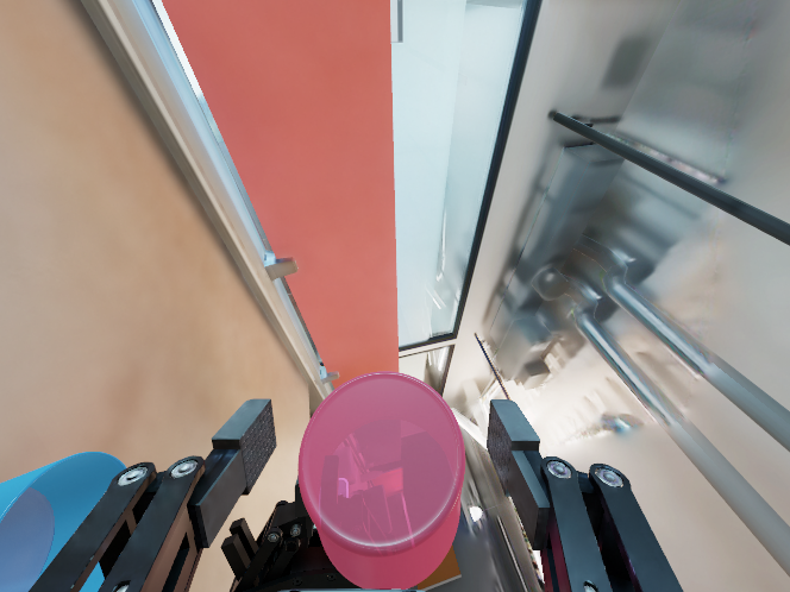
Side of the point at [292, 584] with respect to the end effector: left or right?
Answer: My answer: left.
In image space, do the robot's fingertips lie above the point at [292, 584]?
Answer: Yes.
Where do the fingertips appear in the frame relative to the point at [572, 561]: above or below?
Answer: The fingertips appear above the point at [572, 561] in the frame.
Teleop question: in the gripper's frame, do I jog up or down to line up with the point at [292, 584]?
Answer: The gripper should go down.
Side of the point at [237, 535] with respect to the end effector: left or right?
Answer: My answer: left.
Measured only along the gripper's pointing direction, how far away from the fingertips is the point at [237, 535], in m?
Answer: About 0.028 meters.
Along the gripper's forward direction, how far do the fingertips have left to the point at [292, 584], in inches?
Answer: 0.8 inches in the pointing direction.
